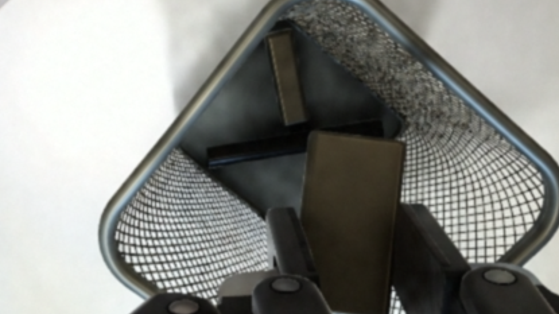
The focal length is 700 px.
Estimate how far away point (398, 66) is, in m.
0.20
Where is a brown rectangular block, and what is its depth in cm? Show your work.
Pixel: (287, 59)
Edges: (277, 31), (296, 123)
Span in the image = sqrt((296 - 277)**2 + (123 - 31)**2) = 94 px
Real span ~ 3.6 cm
Distance from the camera = focal length * real span / span in the image = 700 * 3.6 / 94 = 26.8 cm
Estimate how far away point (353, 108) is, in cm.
28.3
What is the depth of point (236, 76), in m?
0.28
